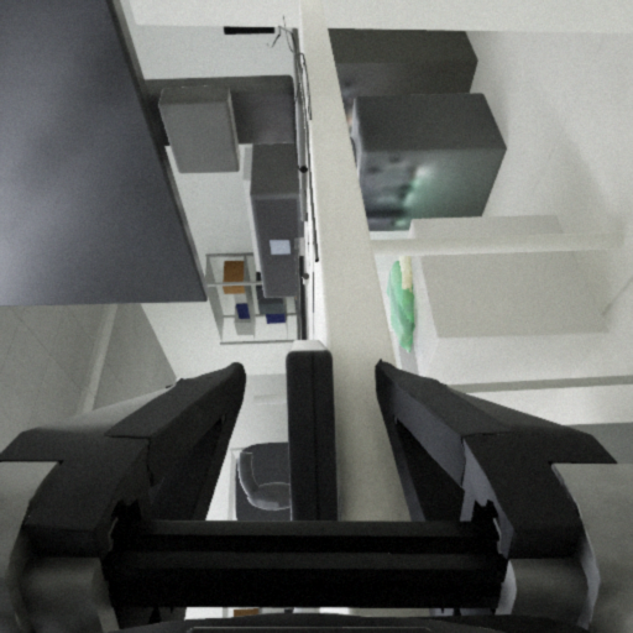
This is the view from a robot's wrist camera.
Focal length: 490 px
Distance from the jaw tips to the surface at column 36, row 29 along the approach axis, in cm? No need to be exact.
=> 35
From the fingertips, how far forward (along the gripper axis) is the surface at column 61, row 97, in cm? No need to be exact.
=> 37
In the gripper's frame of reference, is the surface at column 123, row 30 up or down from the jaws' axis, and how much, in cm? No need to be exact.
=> up 11
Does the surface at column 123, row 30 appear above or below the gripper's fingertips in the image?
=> above
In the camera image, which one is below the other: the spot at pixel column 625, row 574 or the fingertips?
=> the spot at pixel column 625, row 574
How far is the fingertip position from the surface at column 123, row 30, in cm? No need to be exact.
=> 41
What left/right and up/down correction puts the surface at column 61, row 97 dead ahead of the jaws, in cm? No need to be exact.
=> left 24 and up 6
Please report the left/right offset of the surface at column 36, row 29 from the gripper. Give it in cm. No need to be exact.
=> left 23
